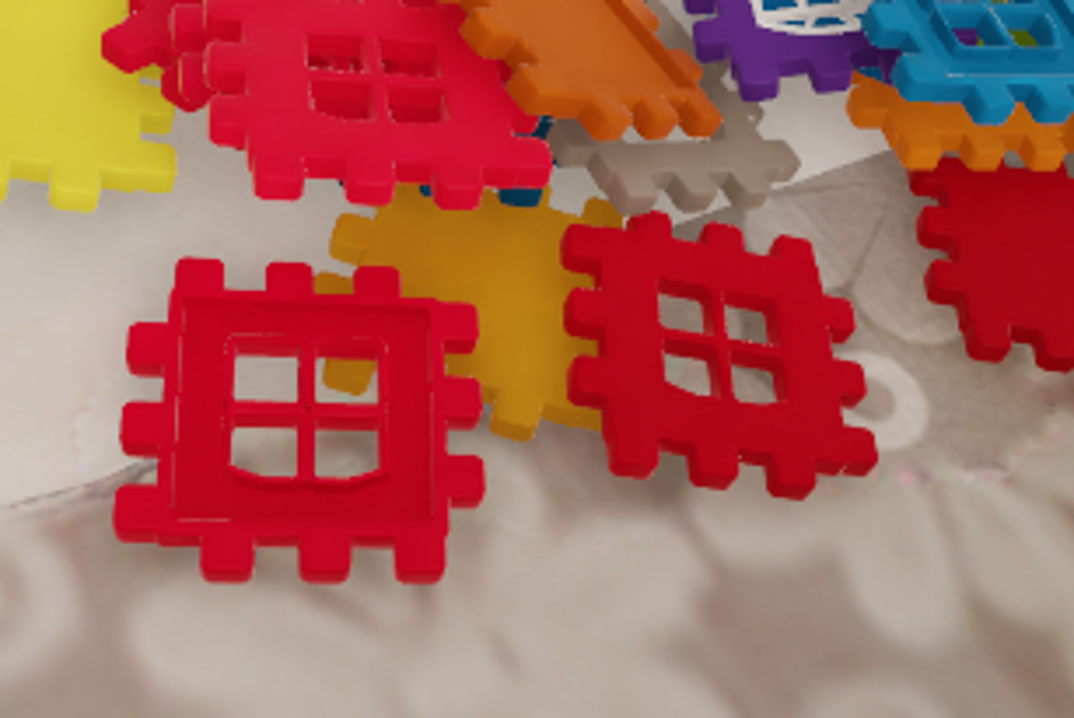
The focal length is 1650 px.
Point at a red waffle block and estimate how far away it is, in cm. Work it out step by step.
Location: (400, 499)
Edge pixels: (122, 415), (446, 433)
Apparent span = sqrt((446 - 122)^2 + (433 - 415)^2) = 324 px
True span ≈ 4.9 cm
Distance = focal length * true span / apparent span = 1650 * 4.9 / 324 = 25.0 cm
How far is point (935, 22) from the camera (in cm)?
31.5
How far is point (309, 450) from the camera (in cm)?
25.5
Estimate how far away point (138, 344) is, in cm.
25.8
